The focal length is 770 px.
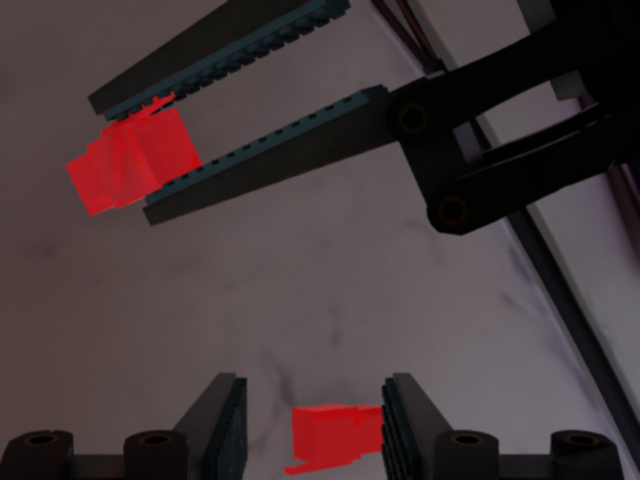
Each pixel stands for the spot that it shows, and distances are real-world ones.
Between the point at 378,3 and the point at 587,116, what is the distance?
0.468ft

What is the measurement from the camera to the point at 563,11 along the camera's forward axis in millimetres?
144

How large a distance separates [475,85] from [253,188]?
0.178 feet

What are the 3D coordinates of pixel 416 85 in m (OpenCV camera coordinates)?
(0.019, -0.031, 0.156)

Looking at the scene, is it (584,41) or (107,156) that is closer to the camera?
(584,41)

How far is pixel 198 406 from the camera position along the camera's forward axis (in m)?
0.175

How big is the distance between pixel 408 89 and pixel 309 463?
0.145 meters

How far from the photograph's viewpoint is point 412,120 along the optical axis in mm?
155

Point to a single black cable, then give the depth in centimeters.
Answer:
[564,302], 31.7 centimeters

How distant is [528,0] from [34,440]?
0.398 feet

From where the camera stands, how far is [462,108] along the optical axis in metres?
0.150

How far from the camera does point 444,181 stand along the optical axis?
159mm

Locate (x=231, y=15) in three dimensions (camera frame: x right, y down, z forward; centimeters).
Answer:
(-1.9, -4.8, 16.4)

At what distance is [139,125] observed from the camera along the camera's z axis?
184 millimetres

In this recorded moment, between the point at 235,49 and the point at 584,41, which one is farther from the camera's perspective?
the point at 235,49

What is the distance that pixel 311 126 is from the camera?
0.166 meters

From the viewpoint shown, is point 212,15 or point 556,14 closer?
point 556,14

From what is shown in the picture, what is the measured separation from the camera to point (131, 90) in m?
0.175

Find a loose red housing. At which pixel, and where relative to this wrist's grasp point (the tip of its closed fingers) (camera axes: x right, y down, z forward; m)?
(329, 429), offset (0.005, 0.014, 0.045)
